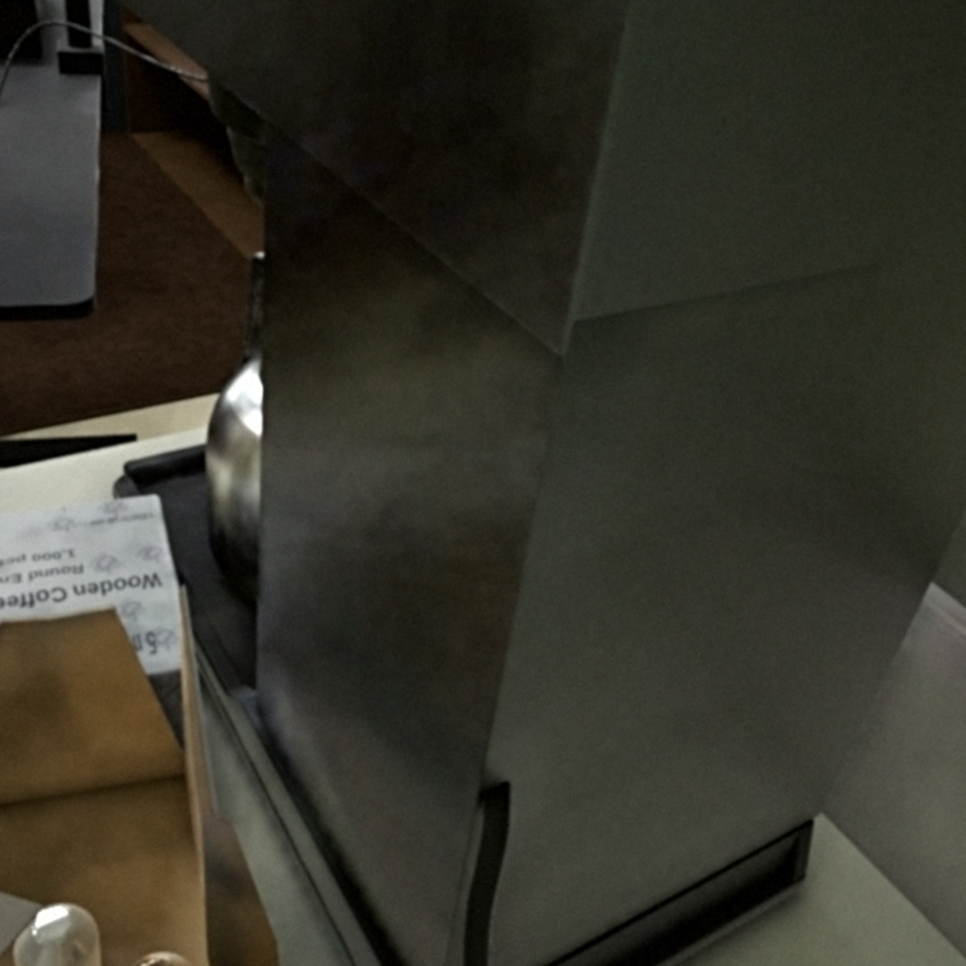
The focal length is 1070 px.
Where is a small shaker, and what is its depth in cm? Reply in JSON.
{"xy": [65, 957], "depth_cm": 41.6}
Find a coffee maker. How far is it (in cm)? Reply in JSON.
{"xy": [528, 279], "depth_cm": 24.9}
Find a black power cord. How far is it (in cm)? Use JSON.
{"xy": [485, 890], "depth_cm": 32.7}
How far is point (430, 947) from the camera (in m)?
0.393
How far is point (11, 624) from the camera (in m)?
0.458
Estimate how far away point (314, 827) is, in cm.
47.6
